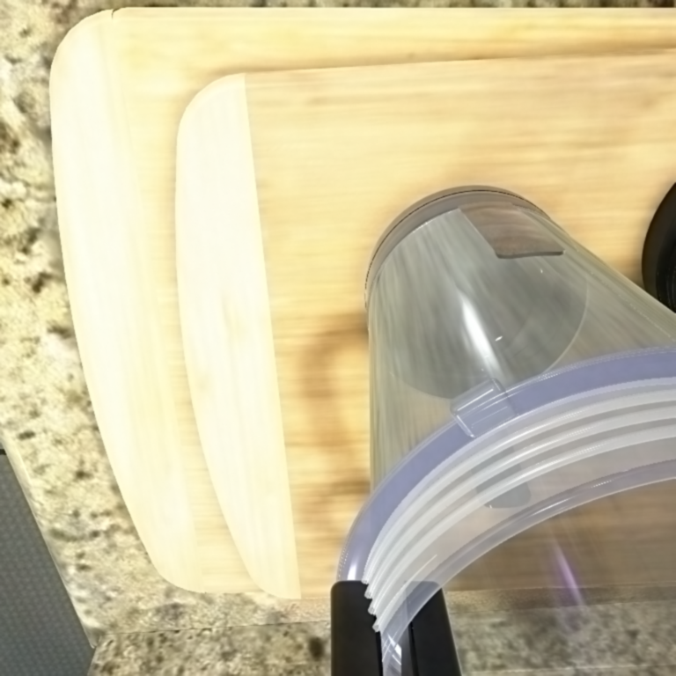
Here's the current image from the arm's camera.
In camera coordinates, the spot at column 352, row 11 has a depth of 9.0 inches.
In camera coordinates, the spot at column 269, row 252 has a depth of 10.1 inches.
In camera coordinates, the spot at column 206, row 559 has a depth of 14.6 inches.
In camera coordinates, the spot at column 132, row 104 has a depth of 9.5 inches.
